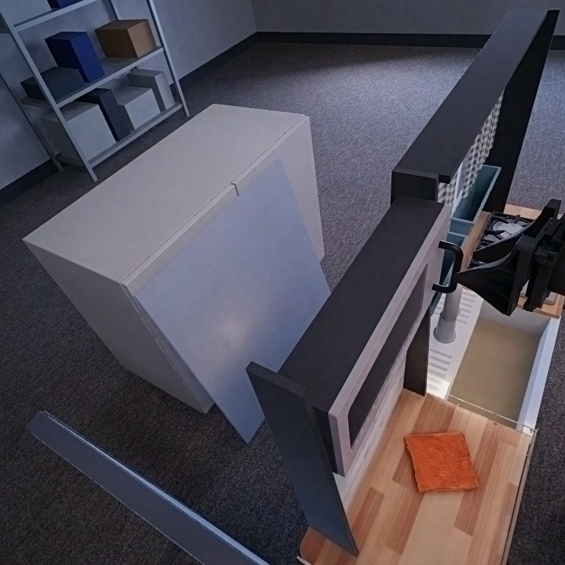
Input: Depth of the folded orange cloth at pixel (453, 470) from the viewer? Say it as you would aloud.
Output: Seven hundred fifty-nine millimetres
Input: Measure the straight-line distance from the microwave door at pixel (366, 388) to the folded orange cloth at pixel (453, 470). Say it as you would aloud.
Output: Four hundred fifty-nine millimetres
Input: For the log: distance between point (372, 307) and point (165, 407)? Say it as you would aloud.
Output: One thousand three hundred twenty-six millimetres
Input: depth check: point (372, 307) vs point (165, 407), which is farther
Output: Point (165, 407)
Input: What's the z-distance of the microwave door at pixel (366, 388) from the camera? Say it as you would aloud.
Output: Four hundred thirty-five millimetres
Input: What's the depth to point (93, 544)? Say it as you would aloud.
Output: One thousand two hundred seventy millimetres
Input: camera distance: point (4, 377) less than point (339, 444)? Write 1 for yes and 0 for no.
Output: 0
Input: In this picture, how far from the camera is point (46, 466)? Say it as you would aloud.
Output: One thousand four hundred seventy-one millimetres
